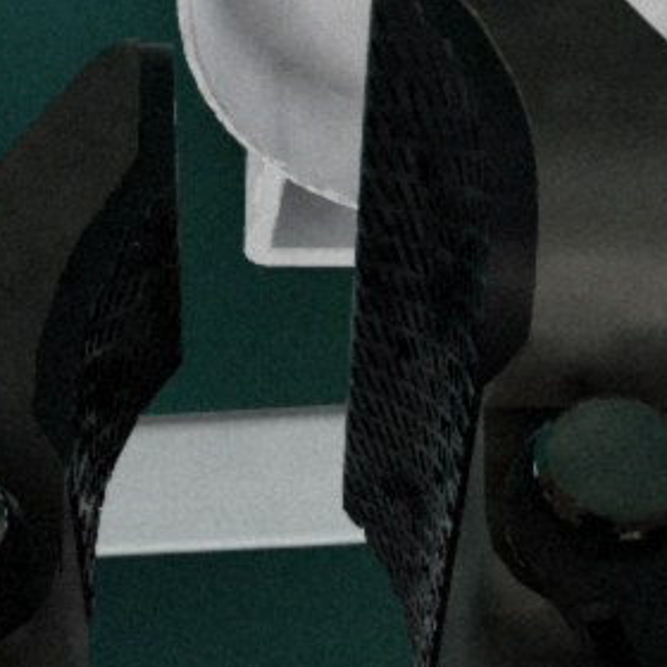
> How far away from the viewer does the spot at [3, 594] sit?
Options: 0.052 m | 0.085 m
0.085 m
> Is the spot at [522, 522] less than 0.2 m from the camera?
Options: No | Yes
Yes
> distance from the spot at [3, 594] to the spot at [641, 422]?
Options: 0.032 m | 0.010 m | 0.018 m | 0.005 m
0.032 m
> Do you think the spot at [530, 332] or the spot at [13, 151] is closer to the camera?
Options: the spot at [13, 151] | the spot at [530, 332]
the spot at [530, 332]
